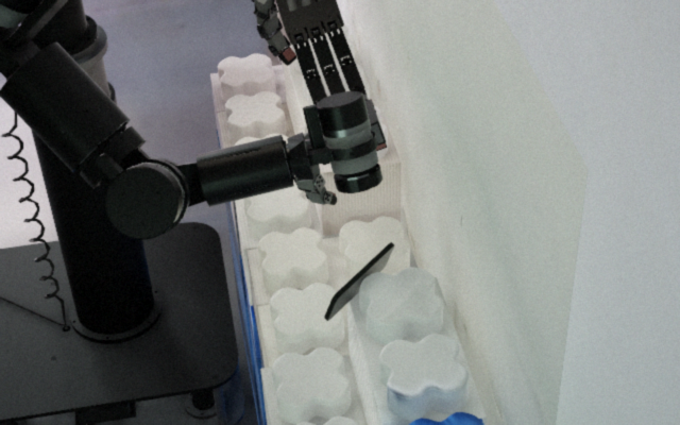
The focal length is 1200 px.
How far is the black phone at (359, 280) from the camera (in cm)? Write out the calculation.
Actual size ≈ 16.2 cm
Endpoints: (325, 314), (395, 246)
Apparent size = √((395 - 325)² + (314 - 246)²) = 98 px
Distance from the camera = focal length · actual size / apparent size = 1200 · 16.2 / 98 = 198.4 cm
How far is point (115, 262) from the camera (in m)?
2.443
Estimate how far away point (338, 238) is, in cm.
225.5
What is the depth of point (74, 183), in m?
2.294
